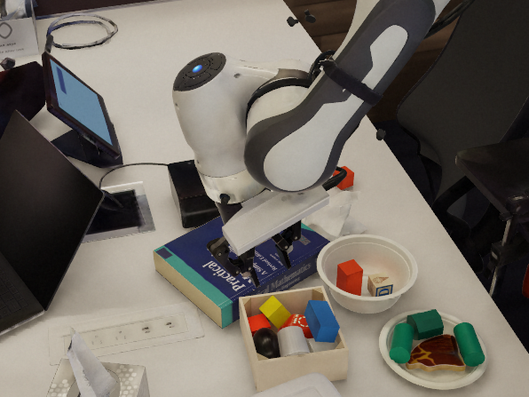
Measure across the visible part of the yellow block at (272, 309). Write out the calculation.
Actual size ≈ 4.0 cm
Edge pixels: (265, 302), (284, 321)
Size in pixels = √((284 - 265)² + (321 - 302)²) = 27 px
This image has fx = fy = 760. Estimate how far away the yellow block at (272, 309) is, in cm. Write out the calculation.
Depth = focal length × actual size / size in pixels = 760 × 4.0 / 27 = 112.6 cm
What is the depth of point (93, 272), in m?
1.310
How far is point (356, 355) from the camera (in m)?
1.122
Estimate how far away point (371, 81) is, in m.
0.755
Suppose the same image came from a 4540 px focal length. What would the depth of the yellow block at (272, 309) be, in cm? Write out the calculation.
Depth = focal length × actual size / size in pixels = 4540 × 4.0 / 27 = 672.6 cm
